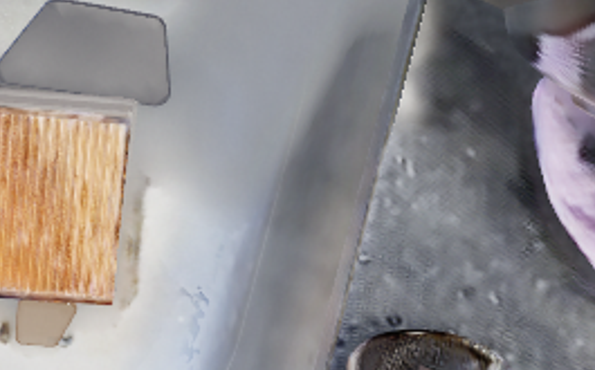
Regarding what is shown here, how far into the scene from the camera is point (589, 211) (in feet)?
1.072

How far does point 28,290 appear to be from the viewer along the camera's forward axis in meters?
0.486

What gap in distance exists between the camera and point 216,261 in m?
0.536

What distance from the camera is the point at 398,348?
0.321 m

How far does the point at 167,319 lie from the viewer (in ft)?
1.783

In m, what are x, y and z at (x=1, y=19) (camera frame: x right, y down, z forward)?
(-0.176, -0.099, 0.521)

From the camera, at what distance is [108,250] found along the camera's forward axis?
1.602 ft

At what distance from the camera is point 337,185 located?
0.393 meters

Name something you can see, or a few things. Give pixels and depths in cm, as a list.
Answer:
- orange pleated filter (16, 187): 47.0 cm

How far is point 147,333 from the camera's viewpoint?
21.41 inches
